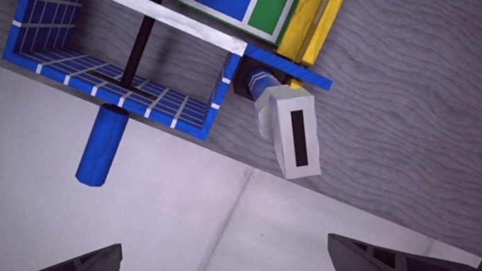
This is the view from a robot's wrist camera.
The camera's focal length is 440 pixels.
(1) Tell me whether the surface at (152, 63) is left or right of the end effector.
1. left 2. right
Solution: 1
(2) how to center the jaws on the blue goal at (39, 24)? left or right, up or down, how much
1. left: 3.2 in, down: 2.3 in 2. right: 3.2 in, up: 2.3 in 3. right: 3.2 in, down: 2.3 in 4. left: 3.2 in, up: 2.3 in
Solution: 4
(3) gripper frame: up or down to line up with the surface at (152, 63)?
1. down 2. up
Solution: 2
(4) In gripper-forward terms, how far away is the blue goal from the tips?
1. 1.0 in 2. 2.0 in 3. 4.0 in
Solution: 3
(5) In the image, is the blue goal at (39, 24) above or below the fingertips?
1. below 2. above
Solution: 2
